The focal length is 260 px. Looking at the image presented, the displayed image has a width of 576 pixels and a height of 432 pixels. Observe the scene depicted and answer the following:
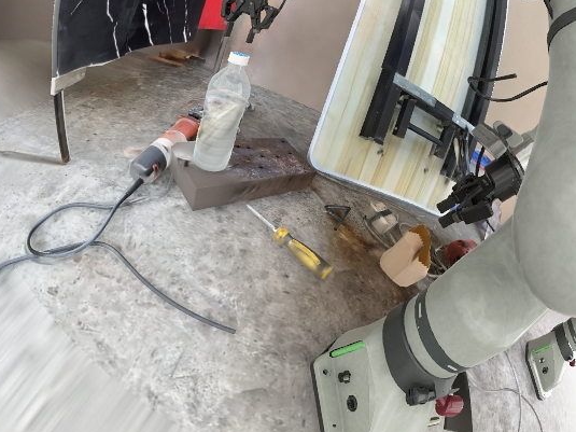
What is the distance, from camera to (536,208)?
0.300ft

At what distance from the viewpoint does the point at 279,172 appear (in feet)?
1.808

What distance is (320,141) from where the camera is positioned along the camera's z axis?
0.694m

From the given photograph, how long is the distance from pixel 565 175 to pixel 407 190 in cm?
76.9

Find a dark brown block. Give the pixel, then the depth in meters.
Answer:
(258, 164), 0.546 meters

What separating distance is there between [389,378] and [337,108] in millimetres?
635

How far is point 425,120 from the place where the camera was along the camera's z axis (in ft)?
2.329

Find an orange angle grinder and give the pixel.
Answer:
[182,130]

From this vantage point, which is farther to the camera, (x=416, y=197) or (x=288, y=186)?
(x=416, y=197)

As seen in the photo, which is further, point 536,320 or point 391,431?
point 391,431

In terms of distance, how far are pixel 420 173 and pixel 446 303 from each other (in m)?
0.683

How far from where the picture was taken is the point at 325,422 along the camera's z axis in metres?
0.258

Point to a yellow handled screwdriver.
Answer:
(306, 252)

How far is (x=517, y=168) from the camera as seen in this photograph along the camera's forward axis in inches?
12.63

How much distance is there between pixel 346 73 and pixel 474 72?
1.652 feet

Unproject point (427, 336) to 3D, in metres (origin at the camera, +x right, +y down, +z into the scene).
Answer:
(0.136, 0.115, 0.209)

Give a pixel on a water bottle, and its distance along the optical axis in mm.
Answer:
(211, 133), 411 mm

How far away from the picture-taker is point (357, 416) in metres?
0.241

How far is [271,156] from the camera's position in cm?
58.8

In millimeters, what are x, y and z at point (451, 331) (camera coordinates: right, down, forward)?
(148, 102, 188)

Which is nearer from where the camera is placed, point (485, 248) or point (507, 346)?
point (507, 346)

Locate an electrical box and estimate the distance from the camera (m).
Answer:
(383,213), 0.639 m
